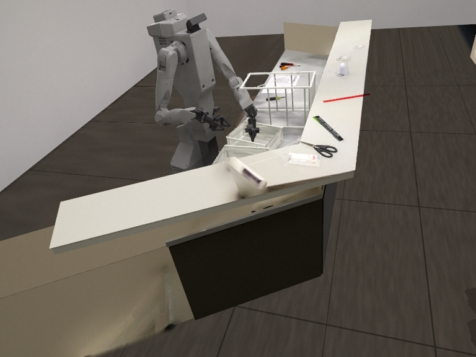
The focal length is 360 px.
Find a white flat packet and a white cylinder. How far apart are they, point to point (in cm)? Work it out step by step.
White flat packet: pixel (306, 159), depth: about 180.4 cm
White cylinder: pixel (247, 172), depth: about 171.1 cm
Gap across the image: about 30.7 cm
Depth gap = 180.4 - 171.1 = 9.3 cm
Total distance = sqrt(gap across the image^2 + depth gap^2) = sqrt(30.7^2 + 9.3^2) = 32.1 cm
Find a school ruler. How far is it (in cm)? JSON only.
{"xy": [339, 137], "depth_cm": 192.7}
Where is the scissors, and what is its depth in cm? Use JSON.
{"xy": [318, 147], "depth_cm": 187.4}
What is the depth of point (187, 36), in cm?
248.1
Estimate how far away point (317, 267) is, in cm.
243.3
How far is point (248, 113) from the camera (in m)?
2.56
